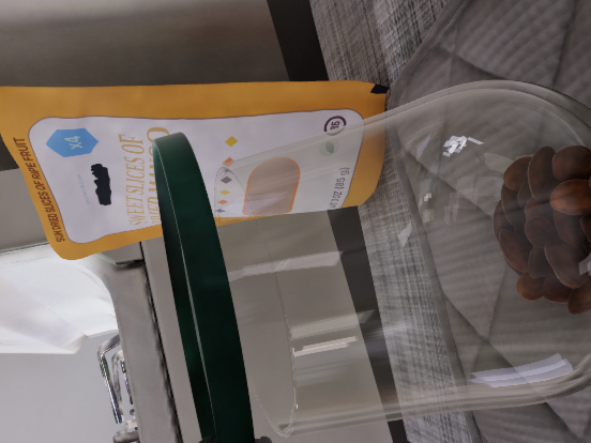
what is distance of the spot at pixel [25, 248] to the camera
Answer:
approximately 0.481 metres
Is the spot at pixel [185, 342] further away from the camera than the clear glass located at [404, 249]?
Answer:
yes
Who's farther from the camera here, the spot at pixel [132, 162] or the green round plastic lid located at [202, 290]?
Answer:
the spot at pixel [132, 162]
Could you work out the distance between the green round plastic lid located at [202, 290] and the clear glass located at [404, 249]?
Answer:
approximately 0.043 metres
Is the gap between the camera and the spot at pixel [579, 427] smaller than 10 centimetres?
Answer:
no
